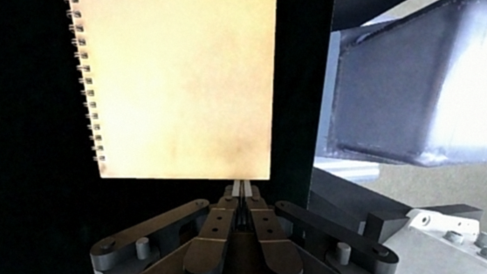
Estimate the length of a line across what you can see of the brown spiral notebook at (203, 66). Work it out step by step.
Real size ≈ 14.6 cm
Endpoints: (75, 66), (274, 66)
Size in pixels = 274 - 75 = 199 px
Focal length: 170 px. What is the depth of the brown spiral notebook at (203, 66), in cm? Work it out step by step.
Depth = focal length × real size / size in pixels = 170 × 14.6 / 199 = 12.5 cm
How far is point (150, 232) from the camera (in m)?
0.079
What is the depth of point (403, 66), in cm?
23.3
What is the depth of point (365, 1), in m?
0.319
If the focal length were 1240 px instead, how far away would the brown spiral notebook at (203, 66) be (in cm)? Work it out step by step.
Depth = focal length × real size / size in pixels = 1240 × 14.6 / 199 = 91.0 cm
